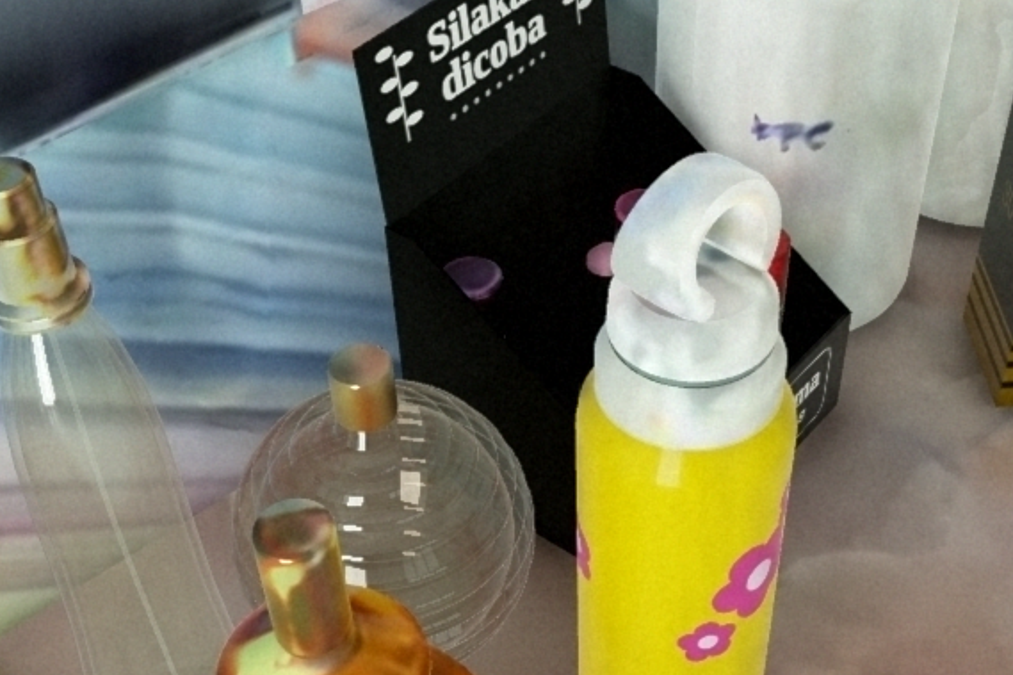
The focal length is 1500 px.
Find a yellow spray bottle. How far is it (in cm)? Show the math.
Position in the image: (643, 526)
Endpoints: (578, 577), (776, 587)
Size in the image = √((776 - 578)² + (587 - 577)²) = 198 px
Actual size ≈ 4.5 cm
Distance from the camera = focal length · actual size / size in the image = 1500 · 4.5 / 198 = 34.1 cm
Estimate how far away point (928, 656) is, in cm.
44.2
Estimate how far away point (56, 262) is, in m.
0.30
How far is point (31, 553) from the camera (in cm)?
45.1
